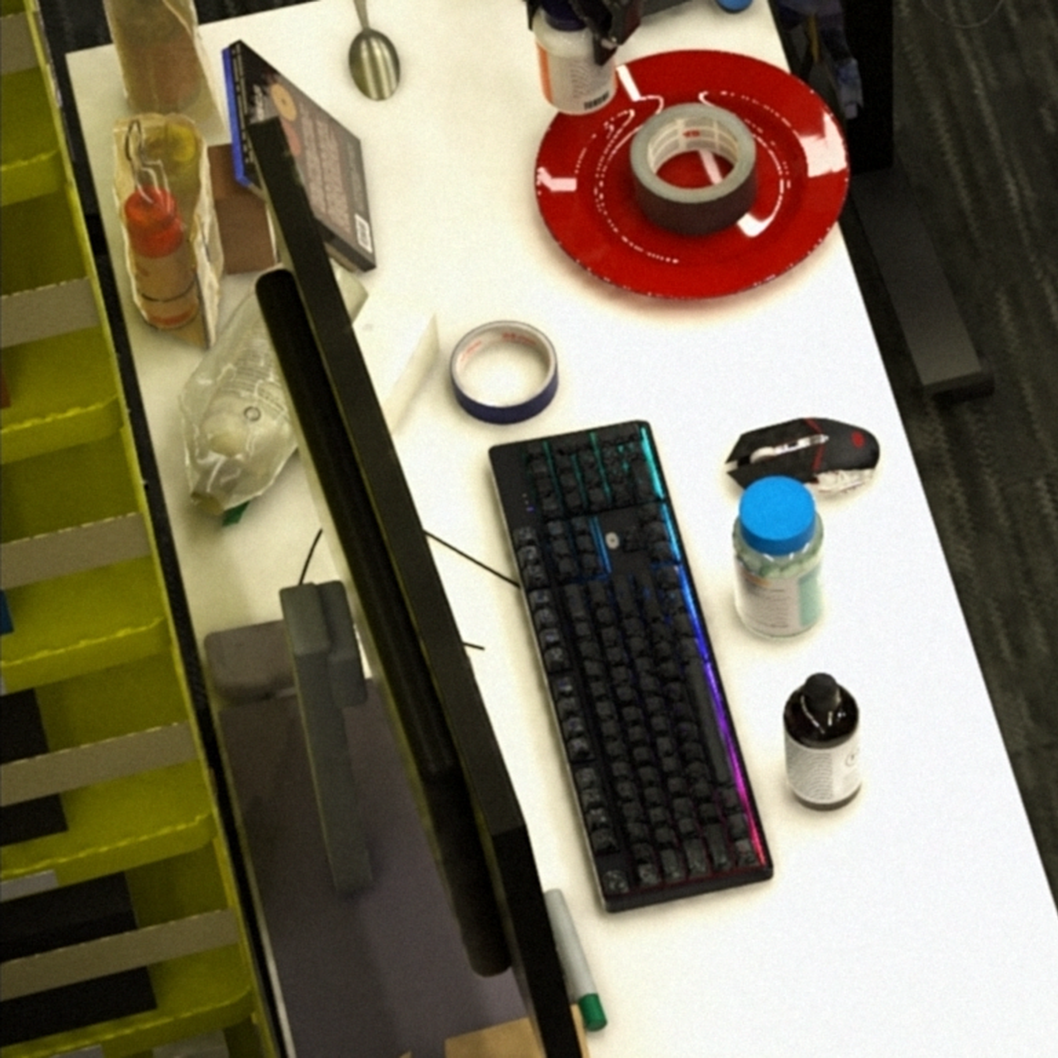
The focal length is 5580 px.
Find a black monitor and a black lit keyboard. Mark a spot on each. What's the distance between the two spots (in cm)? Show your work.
Black monitor: pixel (398, 942), depth ≈ 422.1 cm
Black lit keyboard: pixel (667, 685), depth ≈ 431.8 cm
Difference across the image ≈ 27.9 cm
Depth difference = 431.8 - 422.1 = 9.7 cm
Total distance = sqrt(difference across the image^2 + depth difference^2) = sqrt(27.9^2 + 9.7^2) = 29.5 cm
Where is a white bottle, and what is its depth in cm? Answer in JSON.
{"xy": [569, 84], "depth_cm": 455.1}
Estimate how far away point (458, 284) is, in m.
4.582
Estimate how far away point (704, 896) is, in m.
4.245
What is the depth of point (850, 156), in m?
5.430
